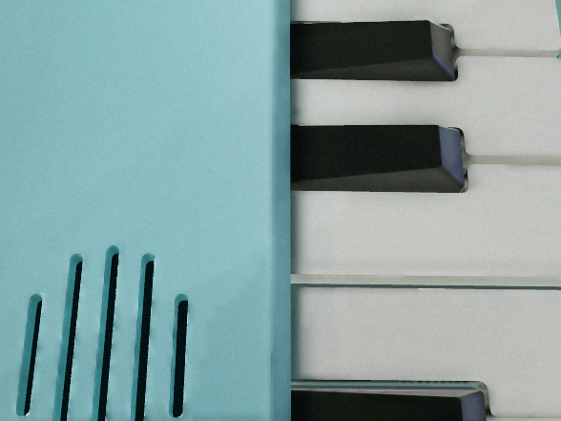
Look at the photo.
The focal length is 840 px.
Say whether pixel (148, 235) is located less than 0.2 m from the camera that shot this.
Yes

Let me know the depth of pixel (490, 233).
It's about 0.099 m away.

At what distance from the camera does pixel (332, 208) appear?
Approximately 0.099 m.

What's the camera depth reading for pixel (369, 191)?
I'd estimate 0.102 m.

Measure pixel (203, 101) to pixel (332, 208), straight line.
Somewhere around 0.020 m.

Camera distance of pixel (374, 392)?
That's 0.092 m.

